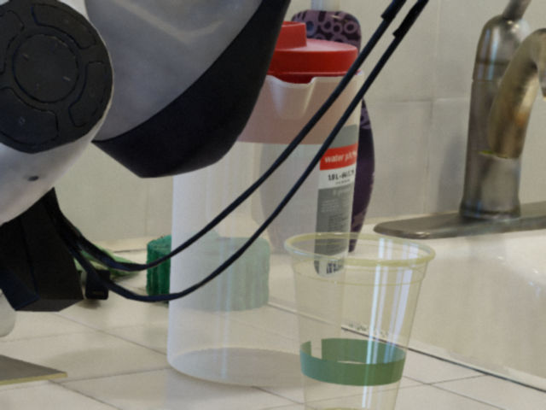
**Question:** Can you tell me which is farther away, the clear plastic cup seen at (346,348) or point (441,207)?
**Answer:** point (441,207)

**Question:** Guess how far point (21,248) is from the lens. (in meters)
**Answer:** 1.12

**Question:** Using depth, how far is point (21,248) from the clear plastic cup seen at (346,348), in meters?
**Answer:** 0.25

